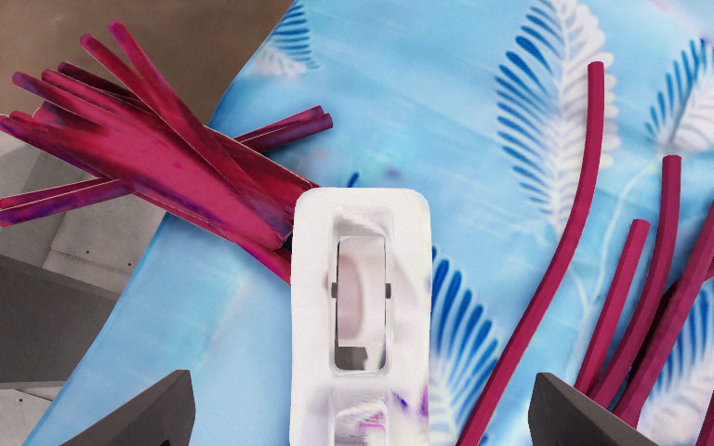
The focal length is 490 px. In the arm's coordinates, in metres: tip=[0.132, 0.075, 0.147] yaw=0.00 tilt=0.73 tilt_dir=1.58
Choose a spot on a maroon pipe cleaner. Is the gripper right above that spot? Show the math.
Maroon pipe cleaner: pixel (641, 382)
Spot straight below the gripper: (359, 385)
Offset right in the picture ≈ 0.108 m
Offset up in the picture ≈ 0.004 m
Picture right, in the arm's axes = (cos(yaw), sin(yaw)) = (cos(0.00), sin(0.00)) = (1.000, 0.000)
Picture up, in the arm's axes = (-sin(yaw), cos(yaw)) = (0.000, 1.000)
Move = offset right × picture right + offset up × picture up = 0.108 × (1.000, 0.000) + 0.004 × (0.000, 1.000) = (0.108, 0.004) m
New position = tip + move = (0.132, 0.075) + (0.108, 0.004) = (0.240, 0.079) m
Length of the move = √(0.108² + 0.004²) = 0.108 m
Lined up (within 0.02 m)? 0.108 ≥ 0.02, so no
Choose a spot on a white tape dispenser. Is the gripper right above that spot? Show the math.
White tape dispenser: pixel (386, 331)
Spot straight below the gripper: (359, 385)
Offset right in the picture ≈ 0.010 m
Offset up in the picture ≈ 0.021 m
Picture right, in the arm's axes = (cos(yaw), sin(yaw)) = (cos(0.00), sin(0.00)) = (1.000, 0.000)
Picture up, in the arm's axes = (-sin(yaw), cos(yaw)) = (0.000, 1.000)
Move = offset right × picture right + offset up × picture up = 0.010 × (1.000, 0.000) + 0.021 × (0.000, 1.000) = (0.010, 0.021) m
New position = tip + move = (0.132, 0.075) + (0.010, 0.021) = (0.142, 0.096) m
Length of the move = √(0.010² + 0.021²) = 0.023 m
Lined up (within 0.02 m)? 0.023 ≥ 0.02, so no
